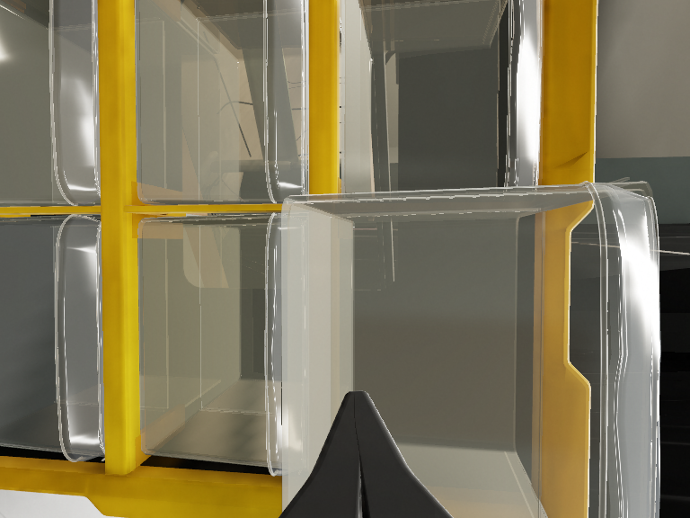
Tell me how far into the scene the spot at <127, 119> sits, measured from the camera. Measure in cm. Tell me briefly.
The z-distance from the camera to the spot at <127, 119> is 21.8 cm.
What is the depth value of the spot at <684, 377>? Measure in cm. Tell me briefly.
The range from the camera to the spot at <684, 377> is 145.9 cm.
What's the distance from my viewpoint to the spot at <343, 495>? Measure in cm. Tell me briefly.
The camera sees the spot at <343, 495> at a depth of 6.8 cm.
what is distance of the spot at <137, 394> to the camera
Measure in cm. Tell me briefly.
The estimated depth of the spot at <137, 394> from the camera is 22.7 cm.
